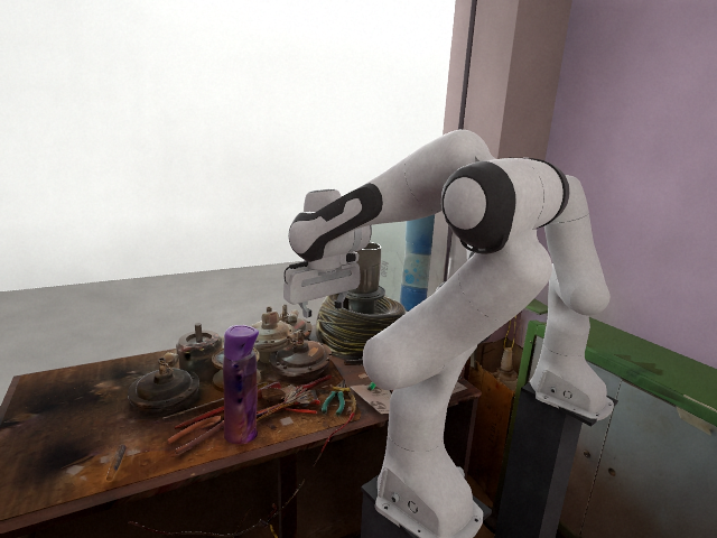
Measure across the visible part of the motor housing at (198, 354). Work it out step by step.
Real size: about 13.2 cm
Edge pixels: (188, 370), (214, 331)
Size in the image = sqrt((214 - 188)^2 + (370 - 331)^2) = 47 px
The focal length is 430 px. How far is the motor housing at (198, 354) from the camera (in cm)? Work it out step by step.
Depth = focal length * real size / size in the image = 430 * 13.2 / 47 = 120.8 cm
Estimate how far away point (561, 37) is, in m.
1.751
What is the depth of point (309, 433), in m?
1.068
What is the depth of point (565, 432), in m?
1.245
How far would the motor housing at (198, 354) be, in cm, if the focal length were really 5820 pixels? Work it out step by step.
Depth = focal length * real size / size in the image = 5820 * 13.2 / 47 = 1634.6 cm
